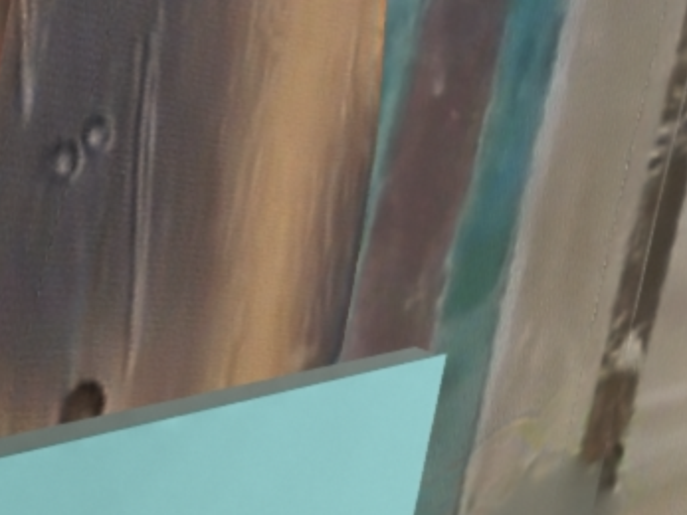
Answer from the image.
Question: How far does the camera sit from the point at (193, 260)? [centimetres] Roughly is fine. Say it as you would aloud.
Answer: Sixty-six centimetres

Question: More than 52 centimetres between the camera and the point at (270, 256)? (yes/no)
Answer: Yes

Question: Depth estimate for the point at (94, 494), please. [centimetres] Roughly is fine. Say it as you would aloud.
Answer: Sixteen centimetres

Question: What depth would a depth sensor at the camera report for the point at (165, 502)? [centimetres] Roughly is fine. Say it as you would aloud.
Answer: Seventeen centimetres

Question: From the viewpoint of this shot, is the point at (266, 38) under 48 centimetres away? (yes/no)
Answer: No

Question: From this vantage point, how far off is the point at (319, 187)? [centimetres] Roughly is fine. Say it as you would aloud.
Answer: Seventy-two centimetres

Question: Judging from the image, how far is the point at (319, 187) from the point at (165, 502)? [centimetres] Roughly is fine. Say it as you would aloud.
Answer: Fifty-five centimetres

